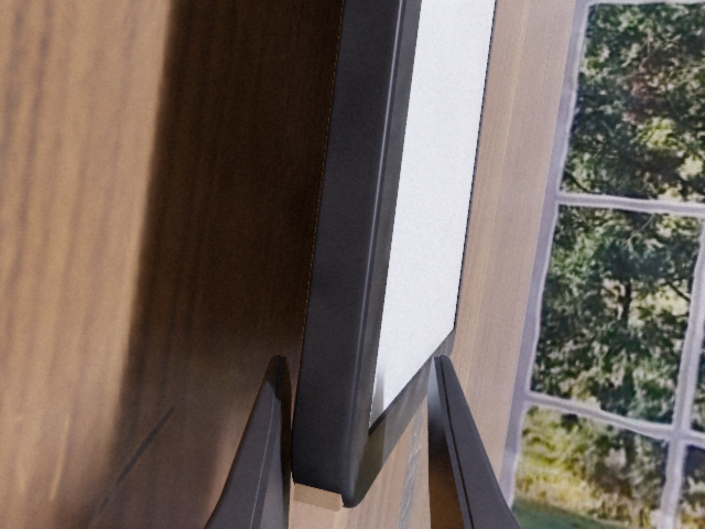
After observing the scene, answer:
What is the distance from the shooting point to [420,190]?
0.412ft

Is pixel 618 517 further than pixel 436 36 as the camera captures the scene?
Yes

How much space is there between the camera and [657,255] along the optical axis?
1.617ft

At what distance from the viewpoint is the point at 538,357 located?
53.1 centimetres

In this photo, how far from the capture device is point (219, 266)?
14.9 centimetres

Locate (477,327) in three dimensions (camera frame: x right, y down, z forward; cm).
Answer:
(9.1, 4.6, 38.7)

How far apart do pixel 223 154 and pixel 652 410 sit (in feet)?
1.597

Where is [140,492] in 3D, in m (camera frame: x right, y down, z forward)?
(-0.054, 0.058, 0.136)

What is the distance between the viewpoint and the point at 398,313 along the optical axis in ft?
0.387

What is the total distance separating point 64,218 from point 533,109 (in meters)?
0.414

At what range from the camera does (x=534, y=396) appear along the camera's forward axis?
52.9 cm

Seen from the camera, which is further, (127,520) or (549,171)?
(549,171)

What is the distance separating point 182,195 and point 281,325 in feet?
0.201

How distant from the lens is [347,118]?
3.36 inches

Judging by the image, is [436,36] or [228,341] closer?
[436,36]

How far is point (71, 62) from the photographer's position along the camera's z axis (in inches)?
4.15

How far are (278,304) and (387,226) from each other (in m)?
0.091
